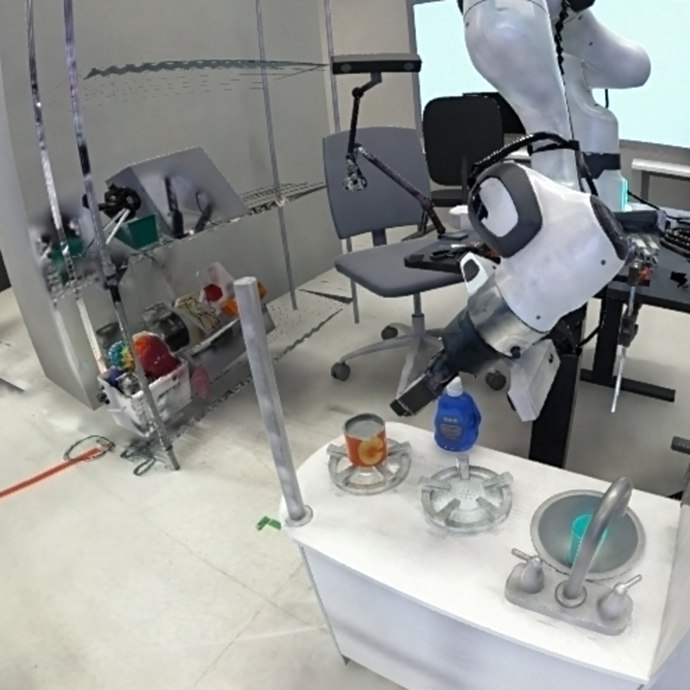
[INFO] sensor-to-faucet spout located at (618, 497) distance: 38.1 cm.
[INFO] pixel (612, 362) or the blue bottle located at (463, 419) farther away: Pixel (612, 362).
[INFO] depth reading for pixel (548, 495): 60.3 cm.
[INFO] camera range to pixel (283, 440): 57.0 cm.
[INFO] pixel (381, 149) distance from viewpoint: 172.8 cm.
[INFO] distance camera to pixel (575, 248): 38.2 cm.
